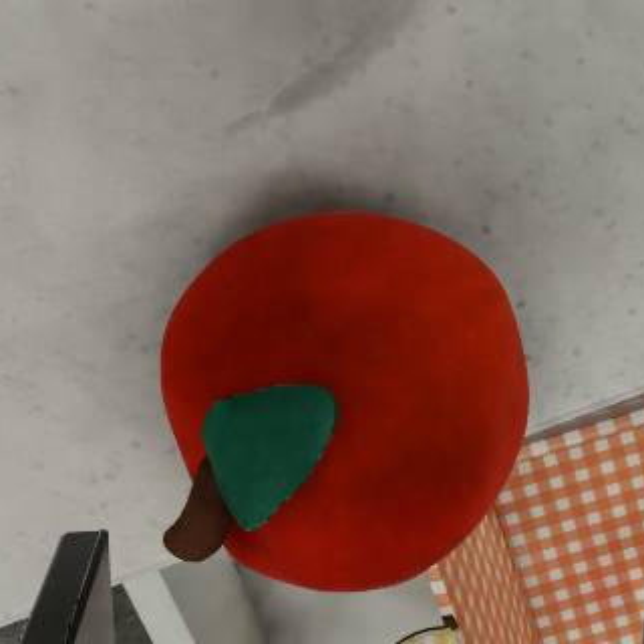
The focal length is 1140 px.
Question: Horizontal and vertical move so the jaws point at the red plush toy at (345, 361)? Answer in a sentence.
Answer: Aligning the claw with the red plush toy at (345, 361) in the gripper's frame takes 0.2 in to the left and 1.0 in up.

Question: Estimate the distance between the camera and the red plush toy at (345, 361). Answer in a sentence.
Answer: From the lens, the red plush toy at (345, 361) is about 8.2 in away.

Question: How much further along its pointing direction must the tool tip go to reach the level of the spot at (439, 500)? Answer in a sentence.
Answer: Ignoring sideways offset, the spot at (439, 500) is ahead of the fingertips along the gripper's pointing direction by 0.9 in.

